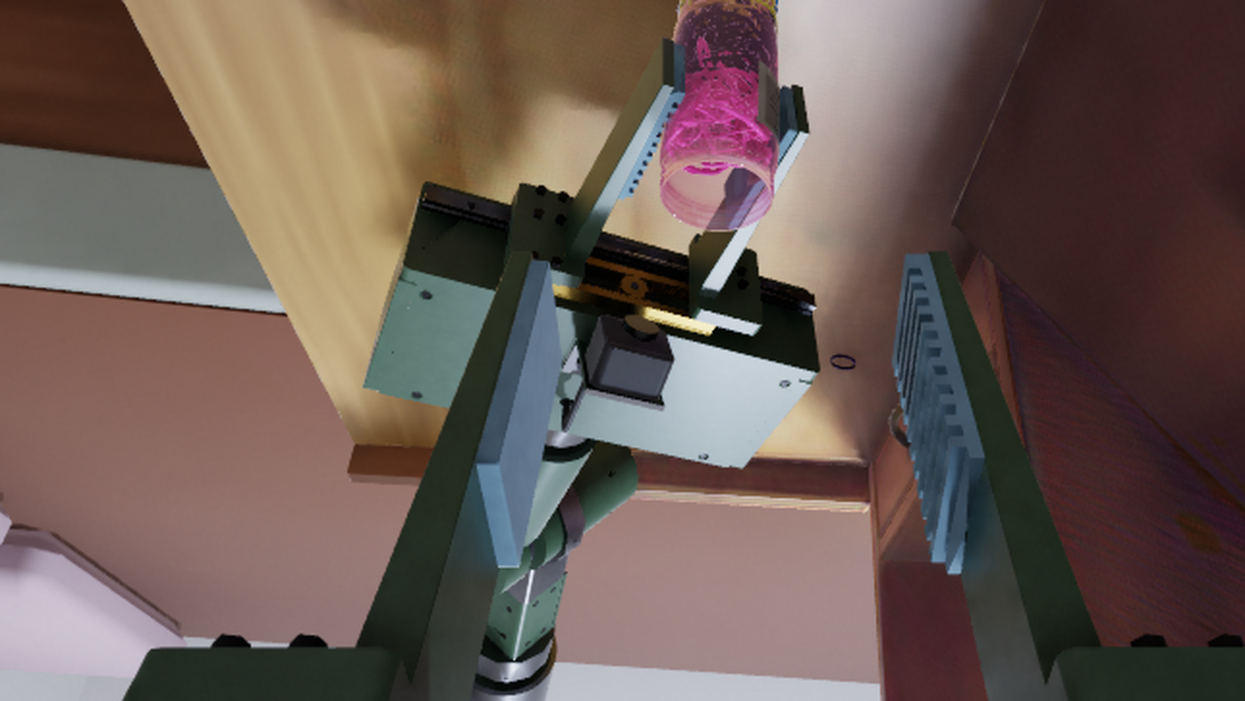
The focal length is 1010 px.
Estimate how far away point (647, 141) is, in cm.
30.4
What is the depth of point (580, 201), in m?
0.34
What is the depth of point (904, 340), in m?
0.17
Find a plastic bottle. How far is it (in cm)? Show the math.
Location: (749, 64)
Edge pixels: (681, 102), (779, 114)
Span in the image = sqrt((779 - 681)**2 + (114 - 102)**2) = 99 px
Real span ~ 3.0 cm
Distance = focal length * real span / span in the image = 1010 * 3.0 / 99 = 30.6 cm
